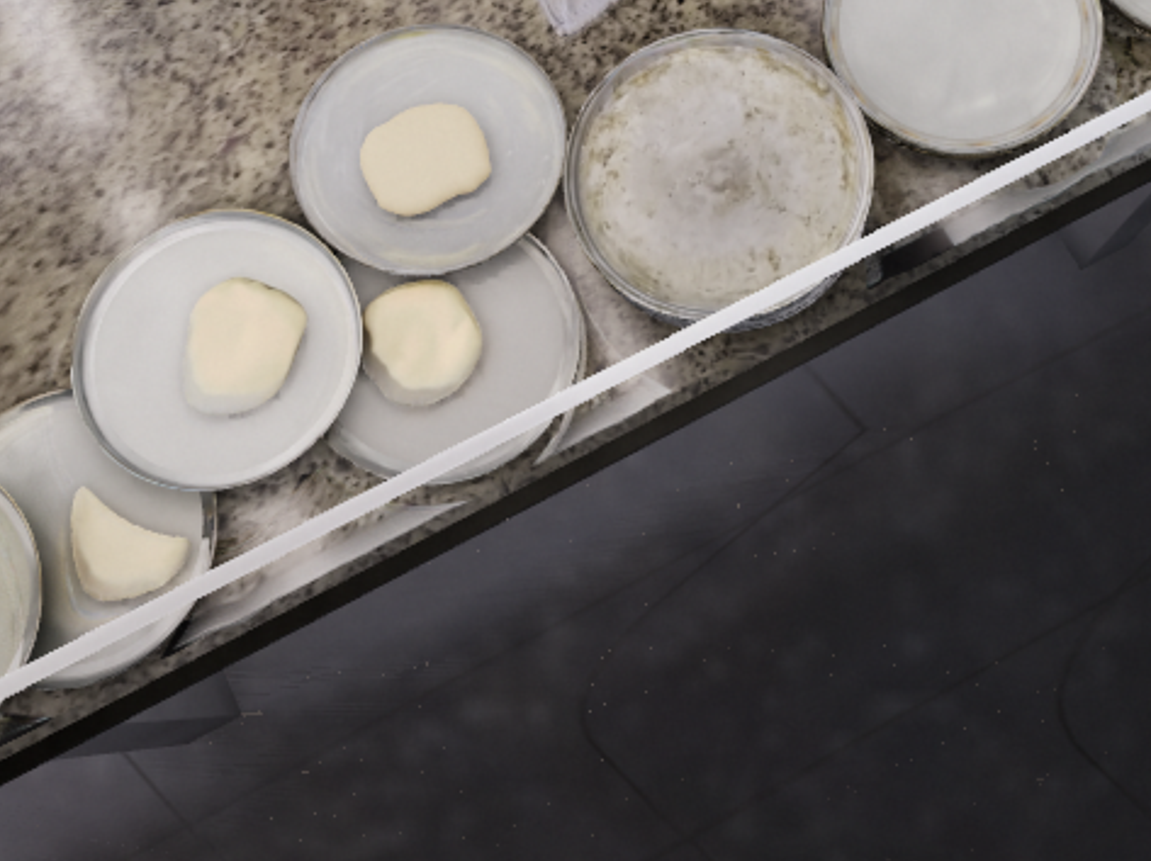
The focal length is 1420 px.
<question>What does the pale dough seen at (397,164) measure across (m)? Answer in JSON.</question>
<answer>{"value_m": 0.15}</answer>
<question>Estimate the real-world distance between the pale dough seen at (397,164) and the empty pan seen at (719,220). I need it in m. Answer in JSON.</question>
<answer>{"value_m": 0.41}</answer>
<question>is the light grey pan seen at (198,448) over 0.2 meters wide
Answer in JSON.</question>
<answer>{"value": true}</answer>
